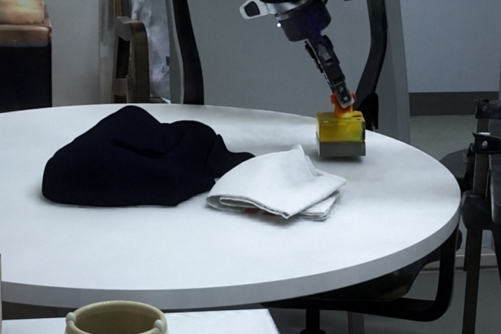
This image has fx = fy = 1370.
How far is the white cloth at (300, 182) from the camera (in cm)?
187.8
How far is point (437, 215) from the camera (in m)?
1.85
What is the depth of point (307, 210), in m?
1.82
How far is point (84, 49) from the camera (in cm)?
345.4
